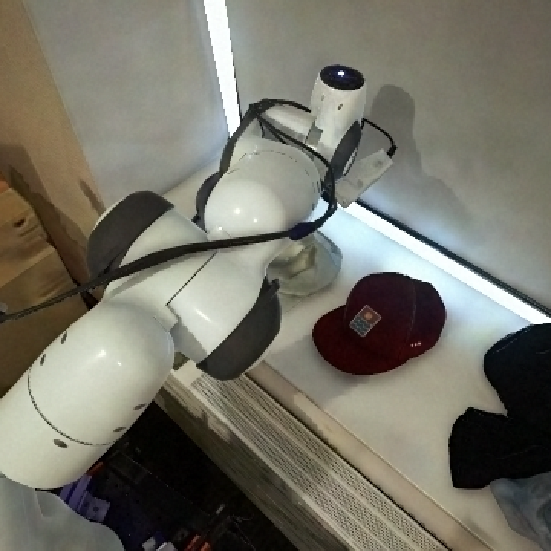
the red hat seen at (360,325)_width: 17.4 cm
